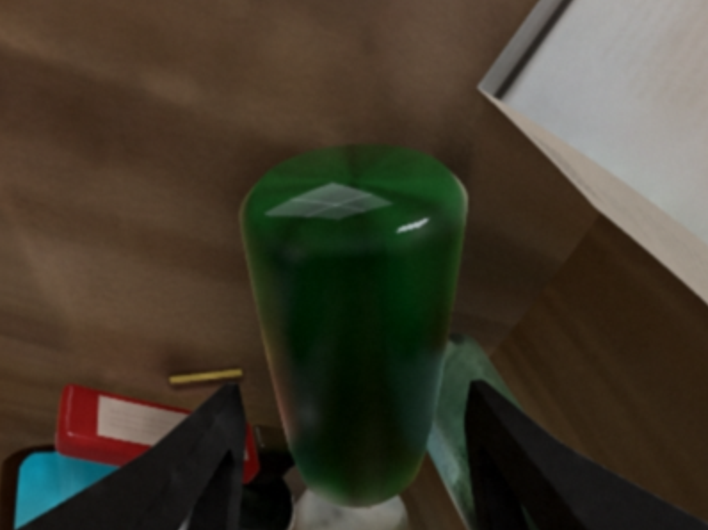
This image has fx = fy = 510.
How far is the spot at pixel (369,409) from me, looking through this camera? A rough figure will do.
11 cm

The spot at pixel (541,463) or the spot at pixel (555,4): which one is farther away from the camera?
the spot at pixel (555,4)

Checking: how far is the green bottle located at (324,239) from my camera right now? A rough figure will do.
8 cm

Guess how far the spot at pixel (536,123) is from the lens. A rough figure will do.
9 cm

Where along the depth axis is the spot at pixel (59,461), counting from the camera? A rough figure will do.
14 cm

